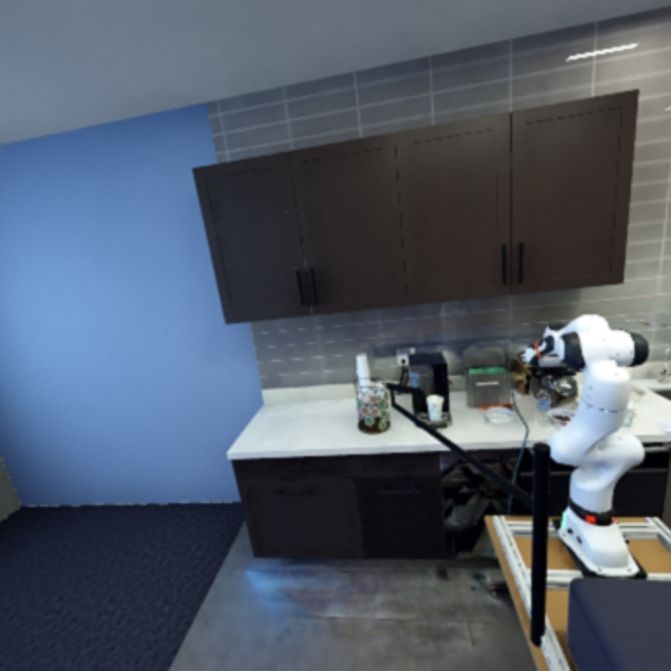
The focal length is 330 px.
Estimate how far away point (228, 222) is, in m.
1.761
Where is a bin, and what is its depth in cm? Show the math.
Location: (488, 360)
Edge pixels: (485, 347), (490, 405)
Span in the image = sqrt((490 - 485)^2 + (405 - 347)^2) = 58 px
Actual span ≈ 34.0 cm
Distance = focal length * actual span / span in the image = 330 * 34.0 / 58 = 193.4 cm
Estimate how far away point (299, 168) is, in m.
1.644
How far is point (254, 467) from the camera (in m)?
1.832
